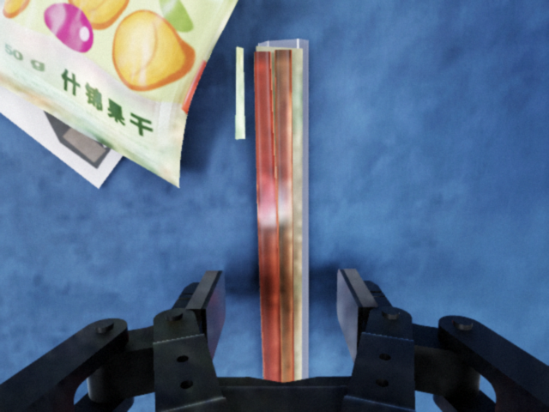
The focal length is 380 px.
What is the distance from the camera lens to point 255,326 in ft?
0.565

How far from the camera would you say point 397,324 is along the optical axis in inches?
4.16

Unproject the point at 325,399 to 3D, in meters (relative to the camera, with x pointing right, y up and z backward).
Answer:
(0.011, -0.040, -0.078)

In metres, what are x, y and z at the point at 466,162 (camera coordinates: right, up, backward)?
(0.079, 0.018, -0.156)

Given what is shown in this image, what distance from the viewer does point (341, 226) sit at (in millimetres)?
162

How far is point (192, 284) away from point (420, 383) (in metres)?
0.086

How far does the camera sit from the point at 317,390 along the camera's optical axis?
8.1 cm

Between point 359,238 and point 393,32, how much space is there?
8.3cm

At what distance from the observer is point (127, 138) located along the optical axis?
5.54 inches

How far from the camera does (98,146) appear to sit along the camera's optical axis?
0.153 meters

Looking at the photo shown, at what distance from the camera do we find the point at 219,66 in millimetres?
149

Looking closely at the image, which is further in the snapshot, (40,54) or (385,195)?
(385,195)

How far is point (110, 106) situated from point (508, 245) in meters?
0.170

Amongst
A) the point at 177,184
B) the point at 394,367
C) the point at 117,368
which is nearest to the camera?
the point at 394,367

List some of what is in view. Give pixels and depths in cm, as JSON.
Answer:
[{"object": "reddish-brown chopsticks", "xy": [275, 136], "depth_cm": 15.0}]

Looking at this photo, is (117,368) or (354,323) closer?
(117,368)

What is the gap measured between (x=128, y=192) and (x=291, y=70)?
84 mm

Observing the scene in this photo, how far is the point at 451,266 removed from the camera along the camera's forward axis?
0.544 feet
